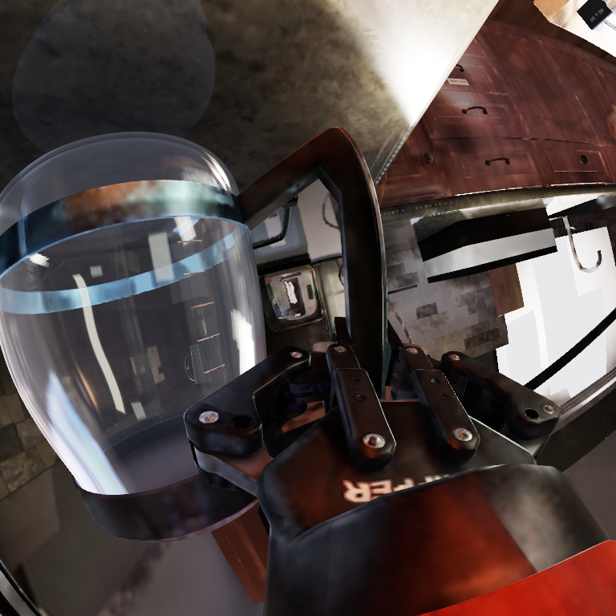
Operator: Would the coffee pot at pixel (223, 520) be more than 17 cm from the camera in this shot? Reply YES or NO.
Robot: NO
Operator: Would the spot at pixel (152, 504) be more than 20 cm from the camera in this shot? Reply YES or NO.
Robot: NO
Operator: Would the spot at pixel (285, 301) be more than 35 cm from the camera in this shot? Reply YES or NO.
Robot: YES
Operator: Would the spot at pixel (332, 167) be more than 26 cm from the camera in this shot? Reply YES or NO.
Robot: NO
Operator: Would the spot at pixel (225, 468) be more than 3 cm from the camera in this shot? Reply YES or NO.
Robot: YES
Operator: Would the spot at pixel (363, 178) be more than 6 cm from the camera in this shot? Reply YES or NO.
Robot: YES
Operator: Not the pixel distance, the real one: how far is the spot at pixel (363, 178) from the coffee pot at pixel (223, 520), in centimeters? Number only.
Robot: 16.8
